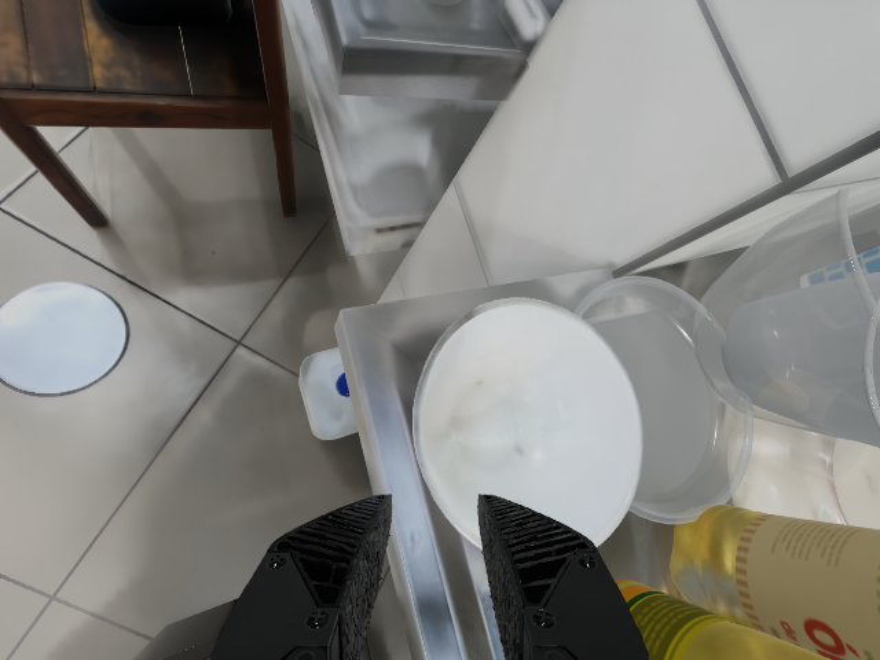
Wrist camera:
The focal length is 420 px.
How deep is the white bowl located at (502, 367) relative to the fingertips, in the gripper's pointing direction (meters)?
~0.115 m

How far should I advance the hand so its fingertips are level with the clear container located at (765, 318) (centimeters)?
~12.4 cm

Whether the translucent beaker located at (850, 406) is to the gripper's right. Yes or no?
Yes

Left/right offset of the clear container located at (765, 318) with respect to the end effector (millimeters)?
220 mm right

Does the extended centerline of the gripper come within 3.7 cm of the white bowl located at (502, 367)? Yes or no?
No

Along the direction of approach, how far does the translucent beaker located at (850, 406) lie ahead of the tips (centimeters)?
~9.1 cm

